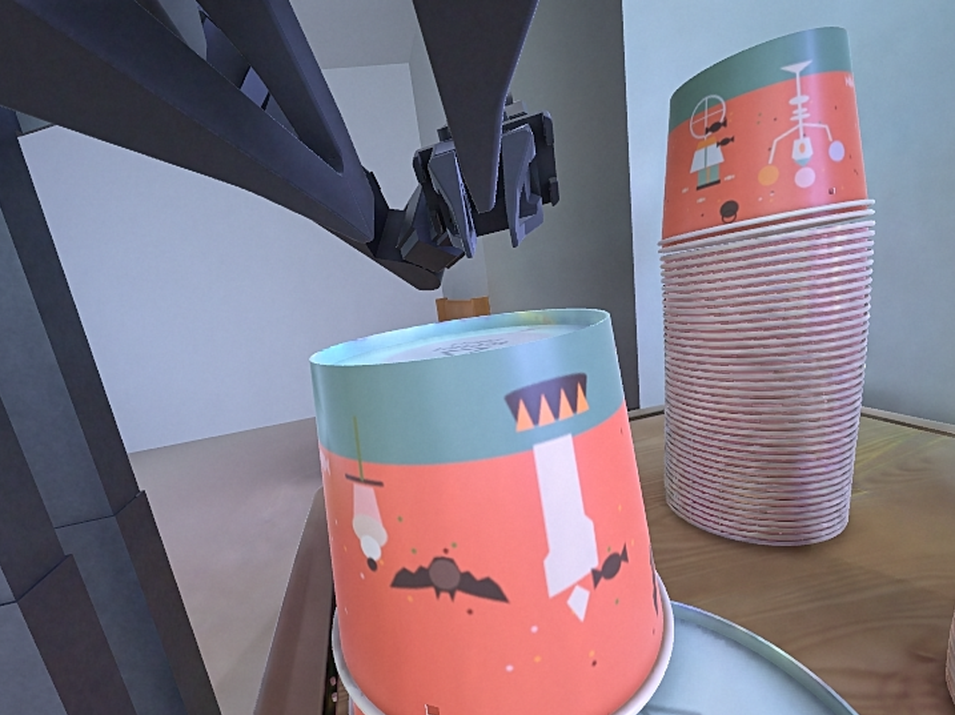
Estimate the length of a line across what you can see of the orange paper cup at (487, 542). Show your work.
True size ≈ 12.2 cm
Edges: (333, 568), (645, 516)
Size in pixels = sqrt((645 - 333)^2 + (568 - 516)^2) = 316 px
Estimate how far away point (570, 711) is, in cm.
13.9
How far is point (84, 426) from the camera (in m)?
0.307
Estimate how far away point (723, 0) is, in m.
0.852
